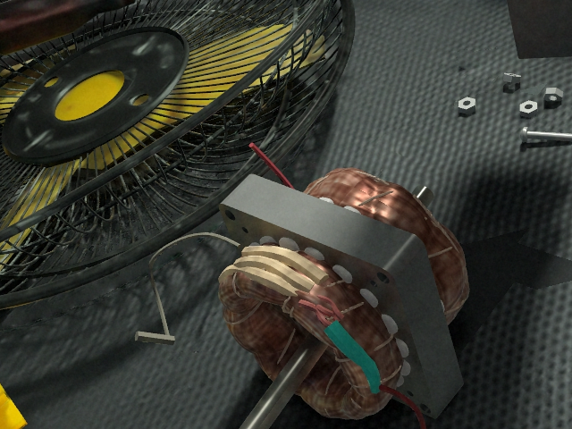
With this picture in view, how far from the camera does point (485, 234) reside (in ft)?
1.605

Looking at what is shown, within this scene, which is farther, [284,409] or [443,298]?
[284,409]

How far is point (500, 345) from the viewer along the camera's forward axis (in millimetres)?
447

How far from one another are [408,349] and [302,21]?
14.1 centimetres

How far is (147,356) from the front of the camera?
494 mm

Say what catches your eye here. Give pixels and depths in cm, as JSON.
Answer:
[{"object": "silver screw", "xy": [542, 136], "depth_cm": 51.5}, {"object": "steel rotor shaft", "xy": [281, 388], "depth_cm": 40.7}, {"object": "fan component", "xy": [167, 58], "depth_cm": 59.0}, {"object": "wire fan guard", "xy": [145, 246], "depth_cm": 47.5}, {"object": "grey stator", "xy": [349, 280], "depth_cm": 39.8}]

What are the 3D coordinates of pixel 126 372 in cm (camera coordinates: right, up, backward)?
(-6.5, -6.4, -49.1)

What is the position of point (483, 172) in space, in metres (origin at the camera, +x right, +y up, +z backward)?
(0.084, 0.018, -0.516)

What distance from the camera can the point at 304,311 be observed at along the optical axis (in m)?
0.391

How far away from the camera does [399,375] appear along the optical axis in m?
0.414

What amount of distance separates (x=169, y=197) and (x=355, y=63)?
4.58 inches

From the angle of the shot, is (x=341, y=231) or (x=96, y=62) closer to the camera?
(x=341, y=231)

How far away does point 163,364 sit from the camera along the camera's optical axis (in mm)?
488

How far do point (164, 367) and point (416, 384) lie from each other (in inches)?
4.48

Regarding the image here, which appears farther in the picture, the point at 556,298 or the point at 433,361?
the point at 556,298

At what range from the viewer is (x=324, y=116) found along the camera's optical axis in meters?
0.576

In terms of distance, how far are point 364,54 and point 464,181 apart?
11.6 centimetres

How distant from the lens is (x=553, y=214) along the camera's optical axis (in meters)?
0.486
